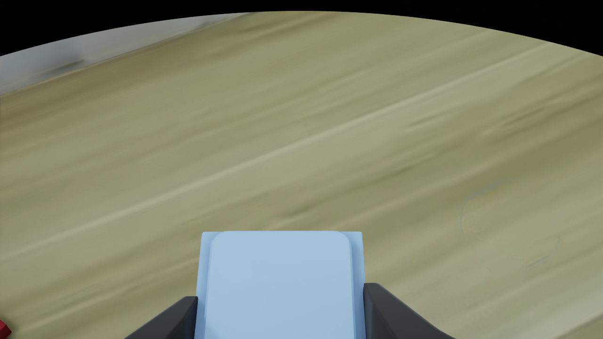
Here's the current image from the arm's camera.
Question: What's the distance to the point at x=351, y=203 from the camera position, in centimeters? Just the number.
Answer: 41.2

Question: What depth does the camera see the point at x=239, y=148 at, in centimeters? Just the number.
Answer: 43.7

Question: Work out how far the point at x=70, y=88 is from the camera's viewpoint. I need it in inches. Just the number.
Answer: 18.5

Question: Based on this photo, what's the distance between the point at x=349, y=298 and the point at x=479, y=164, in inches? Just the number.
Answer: 12.6

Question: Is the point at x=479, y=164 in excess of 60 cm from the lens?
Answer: nope

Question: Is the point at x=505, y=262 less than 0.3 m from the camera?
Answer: nope

